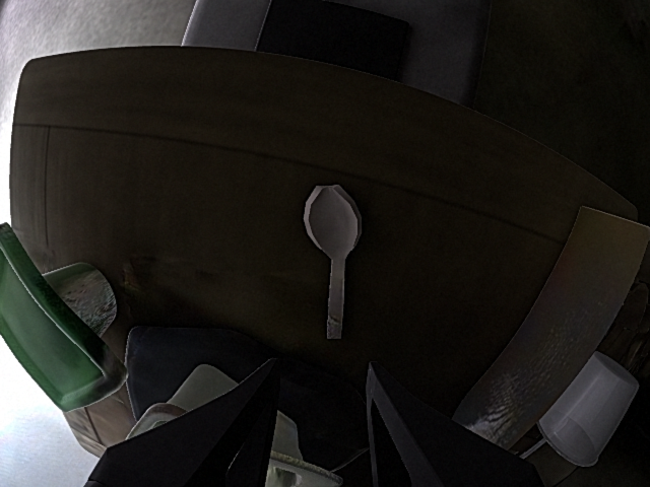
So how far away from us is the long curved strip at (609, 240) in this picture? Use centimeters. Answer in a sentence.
Along the camera's viewing axis, the long curved strip at (609, 240) is 14.5 cm out.
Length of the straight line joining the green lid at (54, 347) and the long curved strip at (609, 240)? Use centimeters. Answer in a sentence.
The segment joining the green lid at (54, 347) and the long curved strip at (609, 240) has a length of 40.5 cm.
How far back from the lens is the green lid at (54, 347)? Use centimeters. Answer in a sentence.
By my estimate, the green lid at (54, 347) is 13.7 cm from the camera.
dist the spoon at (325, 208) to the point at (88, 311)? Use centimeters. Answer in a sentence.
The real-world distance between the spoon at (325, 208) and the point at (88, 311) is approximately 18.7 cm.
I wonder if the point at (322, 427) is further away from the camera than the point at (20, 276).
Yes
